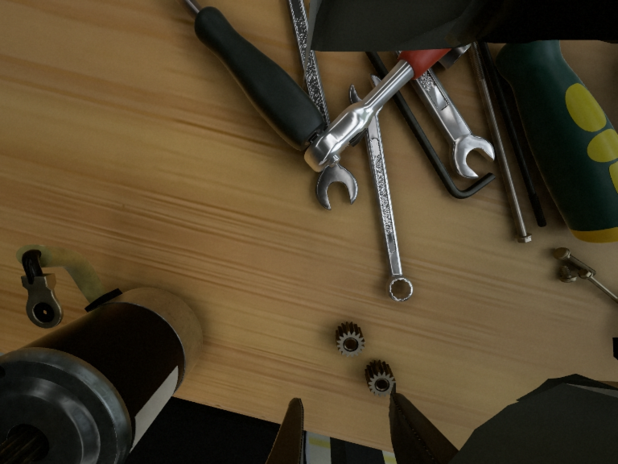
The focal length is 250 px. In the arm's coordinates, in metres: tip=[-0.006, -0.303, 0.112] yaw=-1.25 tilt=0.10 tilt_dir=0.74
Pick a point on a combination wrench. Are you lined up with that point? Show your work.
Combination wrench: pixel (392, 263)
Spot straight below the gripper: (333, 306)
Offset right in the picture ≈ 0.037 m
Offset up in the picture ≈ 0.033 m
Picture right, in the arm's axes = (cos(yaw), sin(yaw)) = (cos(-1.25), sin(-1.25)) = (0.315, -0.949)
Picture up, in the arm's axes = (-sin(yaw), cos(yaw)) = (0.949, 0.315)
Move = offset right × picture right + offset up × picture up = 0.037 × (0.315, -0.949) + 0.033 × (0.949, 0.315) = (0.043, -0.025) m
Goal = tip + move = (-0.006, -0.303) + (0.043, -0.025) = (0.037, -0.328) m
Distance to move = √(0.043² + (-0.025)²) = 0.050 m
Lined up (within 0.02 m)? 0.050 ≥ 0.02, so no
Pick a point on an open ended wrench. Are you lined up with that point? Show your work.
Open ended wrench: pixel (450, 122)
Spot straight below the gripper: (333, 306)
Offset right in the picture ≈ 0.067 m
Offset up in the picture ≈ 0.118 m
Picture right, in the arm's axes = (cos(yaw), sin(yaw)) = (cos(-1.25), sin(-1.25)) = (0.315, -0.949)
Picture up, in the arm's axes = (-sin(yaw), cos(yaw)) = (0.949, 0.315)
Move = offset right × picture right + offset up × picture up = 0.067 × (0.315, -0.949) + 0.118 × (0.949, 0.315) = (0.133, -0.026) m
Goal = tip + move = (-0.006, -0.303) + (0.133, -0.026) = (0.127, -0.329) m
Distance to move = √(0.133² + (-0.026)²) = 0.136 m
Lined up (within 0.02 m)? 0.136 ≥ 0.02, so no
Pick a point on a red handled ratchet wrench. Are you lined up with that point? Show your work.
Red handled ratchet wrench: pixel (357, 116)
Spot straight below the gripper: (333, 306)
Offset right in the picture ≈ 0.010 m
Offset up in the picture ≈ 0.116 m
Picture right, in the arm's axes = (cos(yaw), sin(yaw)) = (cos(-1.25), sin(-1.25)) = (0.315, -0.949)
Picture up, in the arm's axes = (-sin(yaw), cos(yaw)) = (0.949, 0.315)
Move = offset right × picture right + offset up × picture up = 0.010 × (0.315, -0.949) + 0.116 × (0.949, 0.315) = (0.113, 0.027) m
Goal = tip + move = (-0.006, -0.303) + (0.113, 0.027) = (0.107, -0.276) m
Distance to move = √(0.113² + 0.027²) = 0.116 m
Lined up (within 0.02 m)? 0.116 ≥ 0.02, so no
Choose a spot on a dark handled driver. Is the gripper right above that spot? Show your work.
Dark handled driver: pixel (238, 54)
Spot straight below the gripper: (333, 306)
Offset right in the picture ≈ -0.052 m
Offset up in the picture ≈ 0.149 m
Picture right, in the arm's axes = (cos(yaw), sin(yaw)) = (cos(-1.25), sin(-1.25)) = (0.315, -0.949)
Picture up, in the arm's axes = (-sin(yaw), cos(yaw)) = (0.949, 0.315)
Move = offset right × picture right + offset up × picture up = -0.052 × (0.315, -0.949) + 0.149 × (0.949, 0.315) = (0.125, 0.096) m
Goal = tip + move = (-0.006, -0.303) + (0.125, 0.096) = (0.119, -0.207) m
Distance to move = √(0.125² + 0.096²) = 0.158 m
Lined up (within 0.02 m)? 0.158 ≥ 0.02, so no
